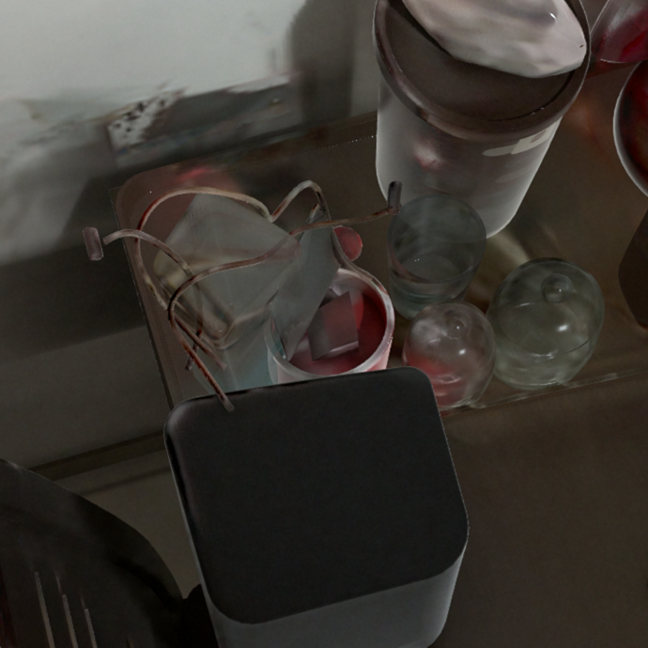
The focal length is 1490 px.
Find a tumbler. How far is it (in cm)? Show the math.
Location: (432, 251)
Opposite edges: (387, 257), (482, 257)
Apparent span = 482 - 387 = 95 px
Physical span ~ 7.1 cm
Depth = focal length * physical span / apparent span = 1490 * 7.1 / 95 = 111.4 cm
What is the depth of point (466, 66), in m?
1.048
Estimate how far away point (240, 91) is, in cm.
123.8
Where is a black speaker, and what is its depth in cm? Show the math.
Location: (345, 548)
Opposite edges: (188, 540), (462, 498)
Apparent span = sqrt((462 - 188)**2 + (540 - 498)**2) = 277 px
Physical span ~ 17.4 cm
Depth = focal length * physical span / apparent span = 1490 * 17.4 / 277 = 93.6 cm
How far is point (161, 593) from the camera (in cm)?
130.5
